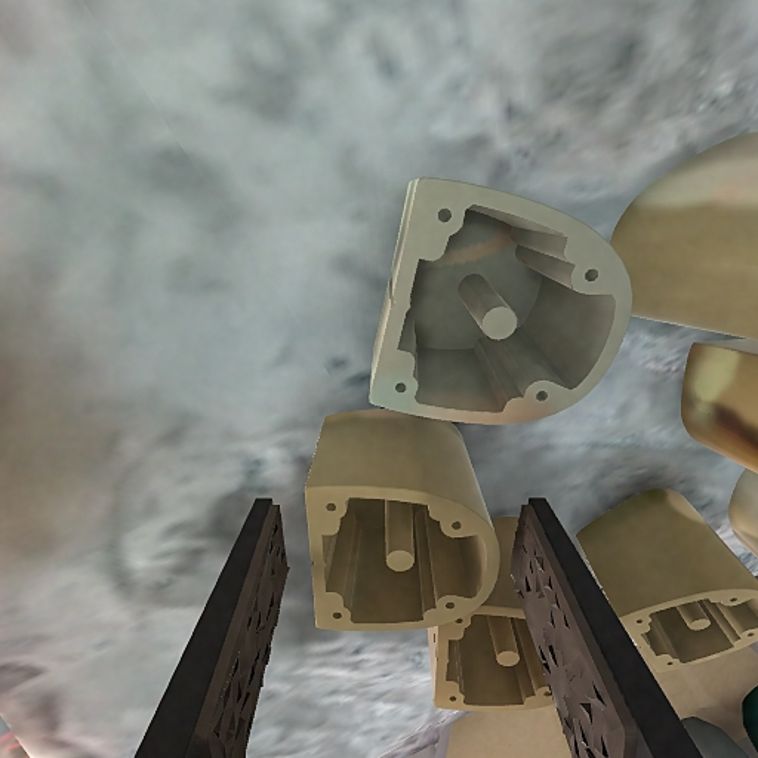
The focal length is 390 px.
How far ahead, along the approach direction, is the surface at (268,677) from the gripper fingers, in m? It's 0.010 m.
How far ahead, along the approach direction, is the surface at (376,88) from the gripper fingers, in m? It's 0.023 m.
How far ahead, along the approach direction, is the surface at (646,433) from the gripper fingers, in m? It's 0.050 m.
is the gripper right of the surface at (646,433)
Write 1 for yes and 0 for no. 0
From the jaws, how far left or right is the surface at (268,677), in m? Estimate: 0.046 m to the left.
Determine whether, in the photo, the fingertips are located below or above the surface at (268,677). In the photo, the fingertips are above the surface at (268,677).
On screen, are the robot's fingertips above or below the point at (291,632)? The robot's fingertips appear above the point at (291,632) in the photo.
